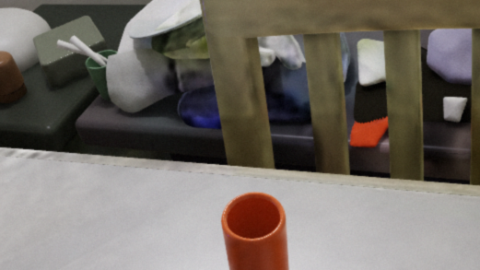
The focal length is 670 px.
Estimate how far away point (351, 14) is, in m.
0.476
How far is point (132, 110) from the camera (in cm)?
108.5
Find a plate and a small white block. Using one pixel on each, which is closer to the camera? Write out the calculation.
Plate: at (136, 29), depth ≈ 107.6 cm
Small white block: at (460, 103), depth ≈ 92.3 cm
Depths: 92.3 < 107.6
Answer: small white block
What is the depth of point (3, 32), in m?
1.266
